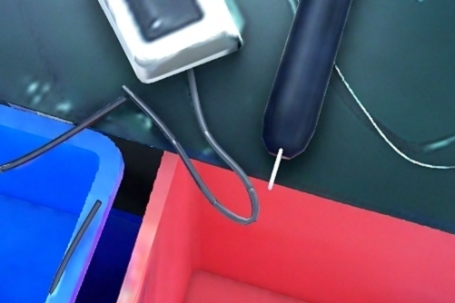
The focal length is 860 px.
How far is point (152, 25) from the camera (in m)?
0.549
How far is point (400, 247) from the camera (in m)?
0.755
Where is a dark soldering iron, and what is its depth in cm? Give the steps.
Location: (284, 109)
Opposite edges: (288, 36), (337, 50)
Span in the image = sqrt((337 - 288)^2 + (50 - 36)^2) = 51 px
Real span: about 3.5 cm
Depth = focal length * real span / span in the image = 860 * 3.5 / 51 = 59.0 cm
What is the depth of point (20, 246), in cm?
92.7
